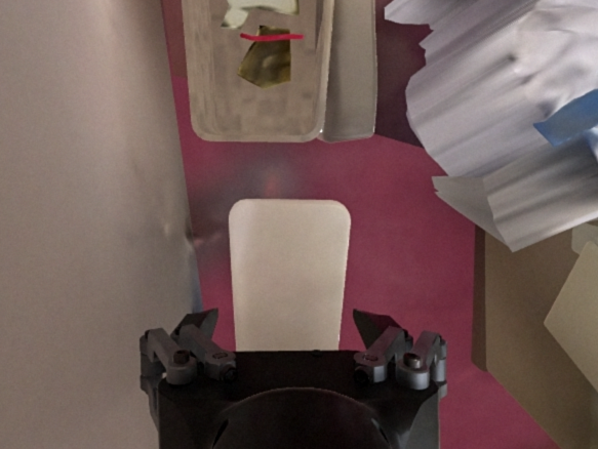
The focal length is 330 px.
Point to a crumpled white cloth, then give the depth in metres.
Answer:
(505, 63), 0.135 metres

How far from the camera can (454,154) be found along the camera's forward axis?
0.153m

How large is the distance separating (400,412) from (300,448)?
0.157 feet

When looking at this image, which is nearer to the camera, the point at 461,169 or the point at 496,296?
the point at 461,169

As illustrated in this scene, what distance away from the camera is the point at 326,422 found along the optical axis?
7.6 centimetres

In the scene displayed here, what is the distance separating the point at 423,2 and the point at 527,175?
0.372 feet

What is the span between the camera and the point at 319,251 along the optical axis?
0.228 m

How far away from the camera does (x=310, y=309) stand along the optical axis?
238 millimetres

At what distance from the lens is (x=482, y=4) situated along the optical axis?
0.176 m

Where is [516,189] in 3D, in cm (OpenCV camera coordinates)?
(8.8, -1.6, 15.3)

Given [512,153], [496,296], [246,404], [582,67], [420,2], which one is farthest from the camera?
[496,296]

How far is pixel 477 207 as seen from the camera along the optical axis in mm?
175

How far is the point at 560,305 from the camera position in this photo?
0.569 ft

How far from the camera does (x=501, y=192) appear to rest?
156mm

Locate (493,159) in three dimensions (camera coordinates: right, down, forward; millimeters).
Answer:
(80, -28, 154)

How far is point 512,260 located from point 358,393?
0.491 ft

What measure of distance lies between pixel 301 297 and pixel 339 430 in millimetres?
161

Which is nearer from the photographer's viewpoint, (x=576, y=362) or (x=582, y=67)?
(x=582, y=67)
